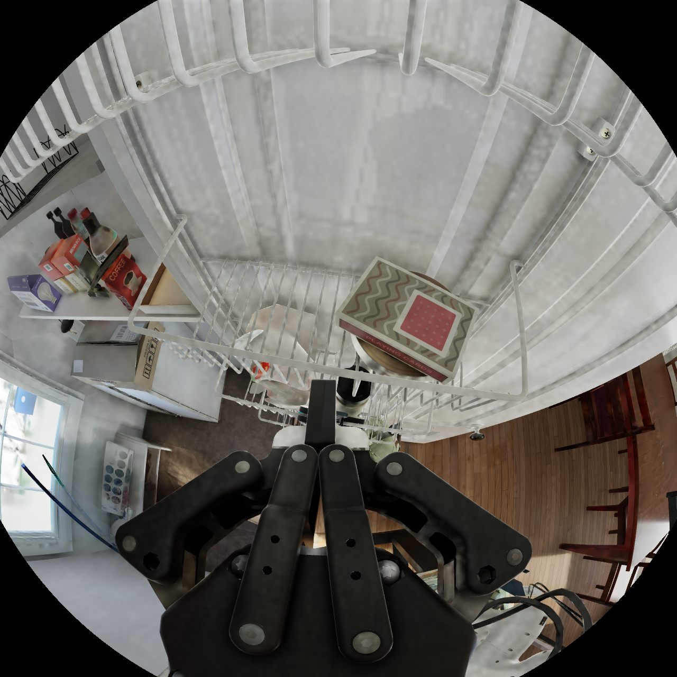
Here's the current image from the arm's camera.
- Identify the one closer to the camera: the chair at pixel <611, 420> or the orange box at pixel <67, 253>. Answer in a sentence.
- From the camera's viewpoint, the closer of the chair at pixel <611, 420> and the orange box at pixel <67, 253> is the orange box.
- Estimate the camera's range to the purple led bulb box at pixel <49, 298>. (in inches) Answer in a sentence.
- The depth at the purple led bulb box at pixel <49, 298> is 20 inches.
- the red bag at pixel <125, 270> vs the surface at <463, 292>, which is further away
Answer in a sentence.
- Comparing the red bag at pixel <125, 270> with the surface at <463, 292>, the object at greater depth is the red bag at pixel <125, 270>.
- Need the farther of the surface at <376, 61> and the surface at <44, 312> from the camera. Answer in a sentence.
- Looking at the surface at <376, 61> and the surface at <44, 312>, the one further back is the surface at <44, 312>.
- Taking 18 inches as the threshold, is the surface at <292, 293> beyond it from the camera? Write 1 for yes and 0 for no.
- 0
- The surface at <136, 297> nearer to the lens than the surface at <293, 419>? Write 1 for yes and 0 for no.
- 1
